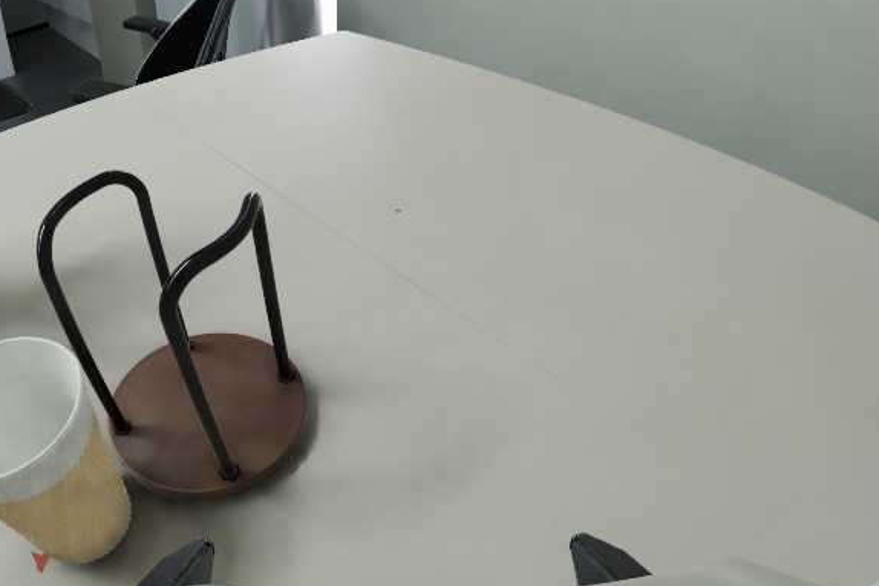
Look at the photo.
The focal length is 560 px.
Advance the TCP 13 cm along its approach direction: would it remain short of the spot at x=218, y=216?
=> Yes.
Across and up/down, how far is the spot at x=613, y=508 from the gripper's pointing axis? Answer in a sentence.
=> It's 10.4 cm right and 7.2 cm down in the gripper's frame.
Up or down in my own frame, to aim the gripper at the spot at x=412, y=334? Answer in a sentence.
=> Move down.
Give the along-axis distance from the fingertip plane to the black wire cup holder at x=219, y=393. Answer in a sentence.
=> That'd be 14.9 cm.
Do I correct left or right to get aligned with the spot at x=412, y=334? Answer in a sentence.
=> It's right for the spot at x=412, y=334.
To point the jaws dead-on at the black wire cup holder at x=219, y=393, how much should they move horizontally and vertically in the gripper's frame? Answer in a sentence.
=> Move 8.2 cm left and 4.3 cm down.
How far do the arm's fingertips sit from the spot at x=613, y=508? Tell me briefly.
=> Around 15.4 cm to the spot at x=613, y=508.
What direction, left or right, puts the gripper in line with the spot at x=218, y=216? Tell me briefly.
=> Left.
